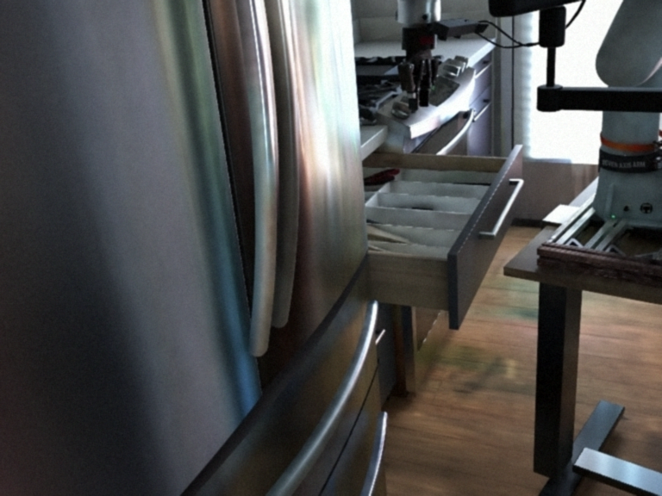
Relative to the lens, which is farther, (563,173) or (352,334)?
(563,173)

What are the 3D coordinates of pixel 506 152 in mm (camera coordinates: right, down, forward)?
(817, -444, 3381)

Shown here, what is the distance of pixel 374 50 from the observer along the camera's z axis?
3108 millimetres

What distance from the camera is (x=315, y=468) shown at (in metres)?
1.083

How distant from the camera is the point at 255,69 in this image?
70.2 cm

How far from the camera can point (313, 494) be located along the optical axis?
1084 mm

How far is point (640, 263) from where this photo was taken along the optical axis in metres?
1.310

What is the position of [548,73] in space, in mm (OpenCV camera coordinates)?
(255, -204, 850)

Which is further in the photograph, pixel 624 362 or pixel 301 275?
pixel 624 362

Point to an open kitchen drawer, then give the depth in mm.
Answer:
(396, 277), 1384 mm

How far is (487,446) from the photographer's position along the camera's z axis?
2.090m

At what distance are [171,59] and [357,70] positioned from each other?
1.730 metres

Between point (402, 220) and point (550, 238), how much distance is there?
14.40 inches

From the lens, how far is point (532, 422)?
2.170 meters

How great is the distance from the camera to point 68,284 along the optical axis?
60.3 cm

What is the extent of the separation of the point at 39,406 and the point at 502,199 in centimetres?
124.2

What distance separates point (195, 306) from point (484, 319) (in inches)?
82.92

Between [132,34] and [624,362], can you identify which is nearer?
[132,34]
